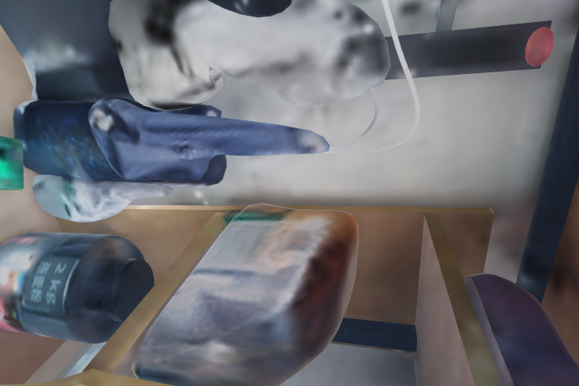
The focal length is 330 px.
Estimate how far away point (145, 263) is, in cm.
67.8
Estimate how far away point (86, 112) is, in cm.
59.0
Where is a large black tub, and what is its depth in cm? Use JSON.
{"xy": [35, 272], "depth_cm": 60.3}
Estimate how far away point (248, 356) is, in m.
0.401
